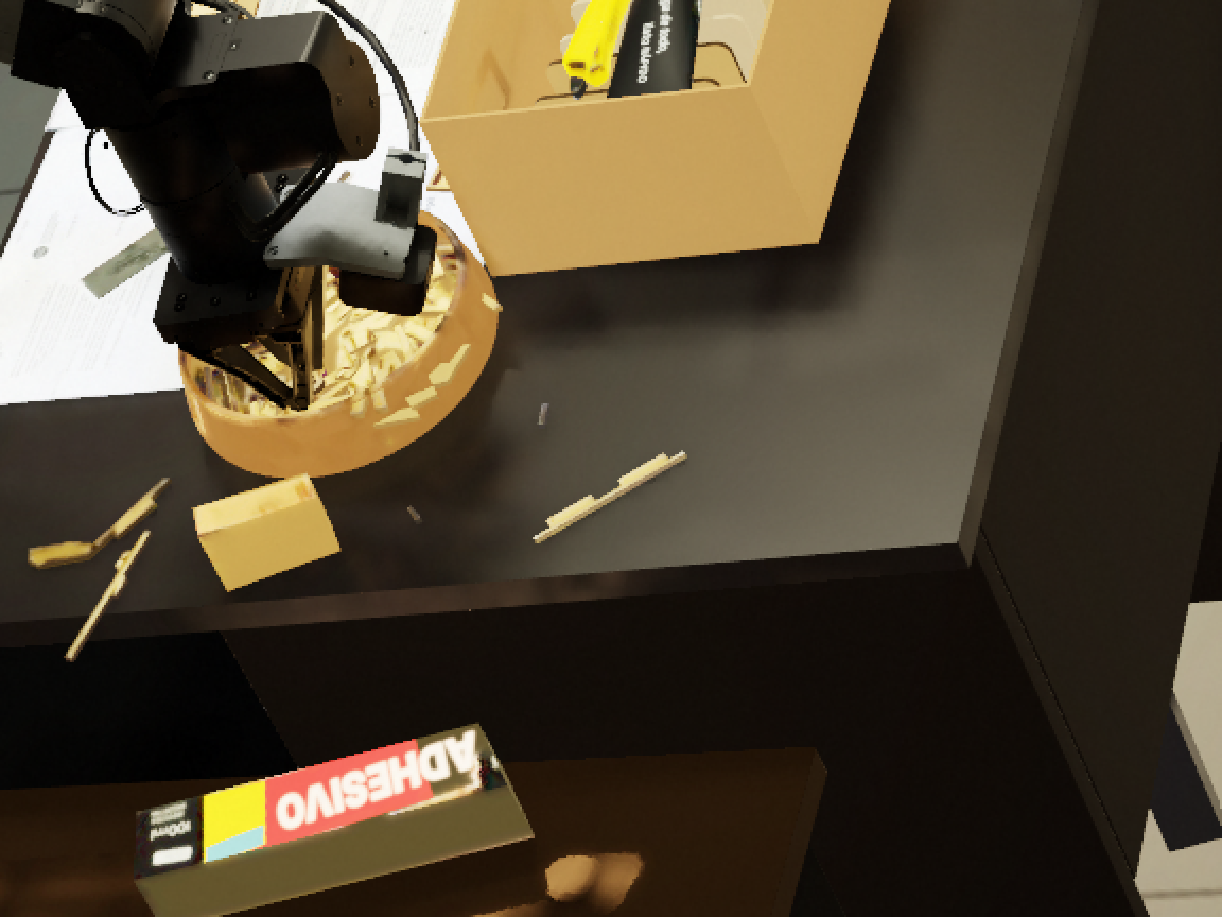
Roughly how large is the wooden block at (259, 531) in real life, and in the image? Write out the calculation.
Physical size ≈ 6.2 cm
Edge pixels: (206, 551), (324, 508)
Size in pixels = √((324 - 206)² + (551 - 508)²) = 126 px
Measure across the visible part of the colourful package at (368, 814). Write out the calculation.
Physical size ≈ 19.1 cm
Edge pixels: (133, 874), (508, 779)
Size in pixels = √((508 - 133)² + (874 - 779)²) = 387 px
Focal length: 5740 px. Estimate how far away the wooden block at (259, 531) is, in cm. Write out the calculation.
Depth = focal length · physical size / size in pixels = 5740 · 6.2 / 126 = 282.4 cm
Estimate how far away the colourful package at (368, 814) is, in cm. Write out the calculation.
Depth = focal length · physical size / size in pixels = 5740 · 19.1 / 387 = 283.3 cm
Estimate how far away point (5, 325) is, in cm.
300.2
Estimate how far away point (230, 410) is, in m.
2.812
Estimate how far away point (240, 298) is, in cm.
274.8
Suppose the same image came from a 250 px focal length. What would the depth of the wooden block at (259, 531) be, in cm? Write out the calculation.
Depth = focal length · physical size / size in pixels = 250 · 6.2 / 126 = 12.3 cm
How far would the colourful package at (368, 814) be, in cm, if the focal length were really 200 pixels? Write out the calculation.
Depth = focal length · physical size / size in pixels = 200 · 19.1 / 387 = 9.9 cm
